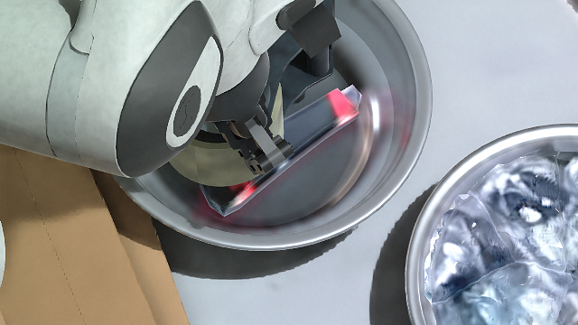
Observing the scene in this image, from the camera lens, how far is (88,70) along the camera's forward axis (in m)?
1.274

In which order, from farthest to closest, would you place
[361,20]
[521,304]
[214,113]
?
[361,20]
[521,304]
[214,113]

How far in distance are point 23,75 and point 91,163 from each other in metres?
0.066

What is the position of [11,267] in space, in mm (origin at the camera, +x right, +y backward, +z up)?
(-208, -1655, -79)

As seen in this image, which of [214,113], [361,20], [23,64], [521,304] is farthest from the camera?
[361,20]

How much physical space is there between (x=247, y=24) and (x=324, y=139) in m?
0.321

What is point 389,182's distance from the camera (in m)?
1.613

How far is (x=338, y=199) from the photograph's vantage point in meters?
1.676

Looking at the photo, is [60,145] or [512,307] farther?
[512,307]

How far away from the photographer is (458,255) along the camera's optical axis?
159.9 centimetres

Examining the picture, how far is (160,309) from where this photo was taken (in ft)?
5.301

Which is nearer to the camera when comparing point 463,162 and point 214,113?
point 214,113

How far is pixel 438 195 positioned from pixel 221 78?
26.9cm

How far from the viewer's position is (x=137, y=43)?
127.4cm

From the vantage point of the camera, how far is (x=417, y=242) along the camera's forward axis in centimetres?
159.4

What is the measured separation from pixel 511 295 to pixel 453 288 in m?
0.044

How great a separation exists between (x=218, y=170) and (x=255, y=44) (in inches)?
8.08

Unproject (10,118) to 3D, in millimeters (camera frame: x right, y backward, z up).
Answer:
(-164, -1299, 26)

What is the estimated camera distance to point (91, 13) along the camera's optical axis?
127.6 cm

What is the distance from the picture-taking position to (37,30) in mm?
1292

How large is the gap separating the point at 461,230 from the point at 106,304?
0.265 meters

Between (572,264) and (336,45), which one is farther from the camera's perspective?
(336,45)

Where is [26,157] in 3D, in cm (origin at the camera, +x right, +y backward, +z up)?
(-19.8, -167.0, 0.4)
